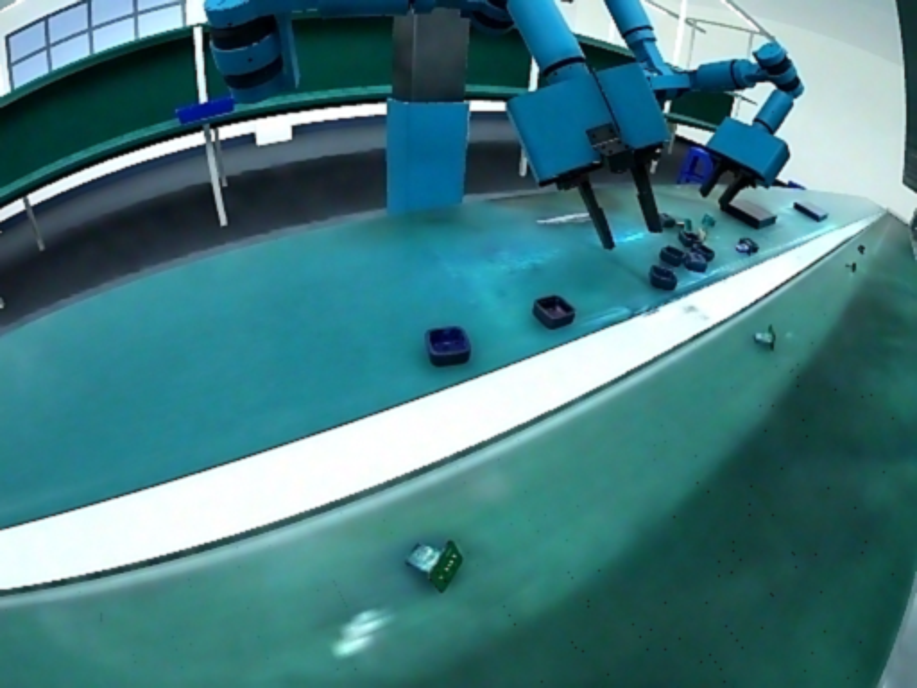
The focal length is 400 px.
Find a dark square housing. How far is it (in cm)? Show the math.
Position in the image: (439, 341)
Endpoints: (426, 349), (471, 343)
Span in the image = √((471 − 426)² + (349 − 343)²) = 45 px
Actual span ≈ 3.3 cm
Depth = focal length × actual span ÷ span in the image = 400 × 3.3 ÷ 45 = 29.3 cm
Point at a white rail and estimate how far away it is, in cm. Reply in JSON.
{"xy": [196, 509], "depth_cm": 18.5}
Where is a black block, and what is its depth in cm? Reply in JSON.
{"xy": [749, 215], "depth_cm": 65.8}
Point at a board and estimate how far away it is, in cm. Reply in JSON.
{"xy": [432, 558], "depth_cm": 18.1}
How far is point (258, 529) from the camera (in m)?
0.186
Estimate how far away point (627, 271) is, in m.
0.435
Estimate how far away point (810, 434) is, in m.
0.257
